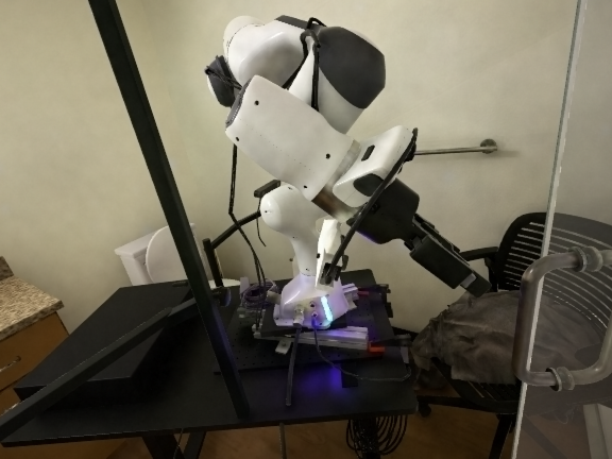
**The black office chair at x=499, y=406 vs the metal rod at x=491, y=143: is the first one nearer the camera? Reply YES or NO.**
YES

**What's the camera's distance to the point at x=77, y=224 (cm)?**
162 cm

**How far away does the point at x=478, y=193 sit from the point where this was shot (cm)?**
125 cm

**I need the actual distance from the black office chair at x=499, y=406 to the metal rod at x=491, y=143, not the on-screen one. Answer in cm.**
88 cm

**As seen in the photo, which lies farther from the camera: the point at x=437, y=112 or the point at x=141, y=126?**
The point at x=437, y=112

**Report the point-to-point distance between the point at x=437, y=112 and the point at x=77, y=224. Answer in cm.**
183 cm

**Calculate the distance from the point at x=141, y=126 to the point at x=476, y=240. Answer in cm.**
133 cm

